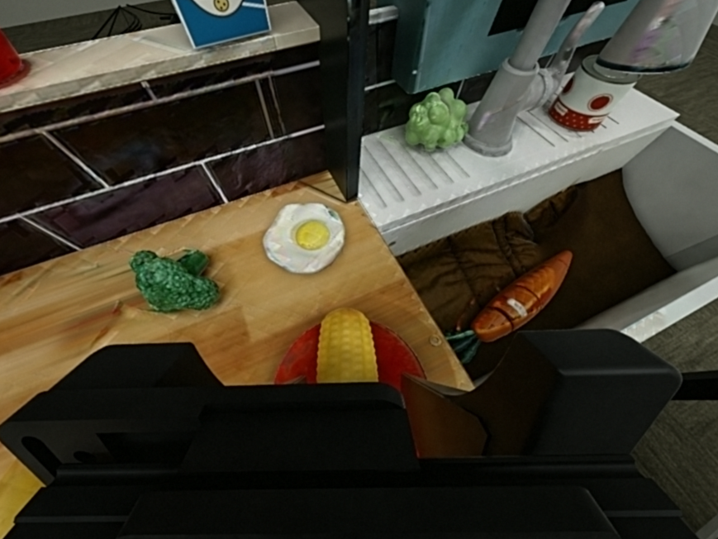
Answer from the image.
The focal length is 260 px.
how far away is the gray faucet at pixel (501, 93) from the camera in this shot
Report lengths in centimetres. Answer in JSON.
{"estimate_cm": 23.6}

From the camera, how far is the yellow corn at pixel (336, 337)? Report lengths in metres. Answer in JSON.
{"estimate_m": 0.148}

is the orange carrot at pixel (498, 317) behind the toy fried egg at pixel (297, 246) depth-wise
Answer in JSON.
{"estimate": true}

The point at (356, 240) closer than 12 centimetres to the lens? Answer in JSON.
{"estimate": false}

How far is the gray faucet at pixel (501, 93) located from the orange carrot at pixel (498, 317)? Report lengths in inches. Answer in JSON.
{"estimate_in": 8.5}

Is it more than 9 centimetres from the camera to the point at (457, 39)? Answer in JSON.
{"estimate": true}

